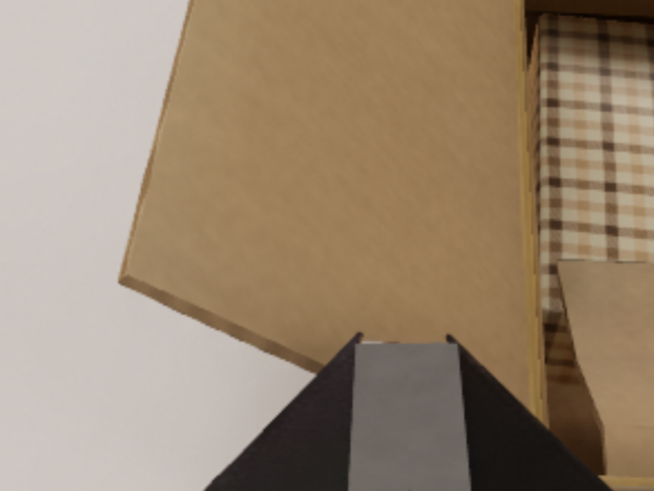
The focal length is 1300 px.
Which sits closer to the camera, the point at [204, 280] or the point at [74, 436], in this frame?
point at [204, 280]
Which sits closer to the camera, the point at [485, 418] or the point at [297, 347], in this frame?
point at [485, 418]
Guess how far the point at [590, 123] is from the lens. In millimetres, please. Digits only.
327
Looking at this photo, what's the depth of the point at [139, 170]? In millimetres, please. Digits only.
359
Find the depth of the point at [18, 233]. In millimetres, please. Digits only.
344
